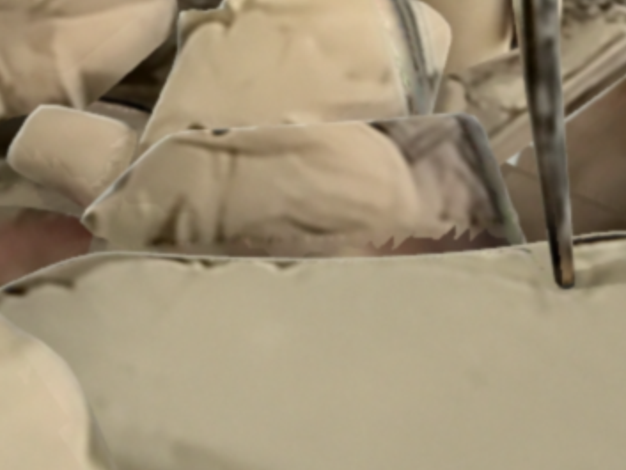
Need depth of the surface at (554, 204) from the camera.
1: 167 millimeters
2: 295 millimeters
2
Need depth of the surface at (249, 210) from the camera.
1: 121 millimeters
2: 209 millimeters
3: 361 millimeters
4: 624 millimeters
3
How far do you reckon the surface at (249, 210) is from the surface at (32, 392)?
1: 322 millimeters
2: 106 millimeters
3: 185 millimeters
3
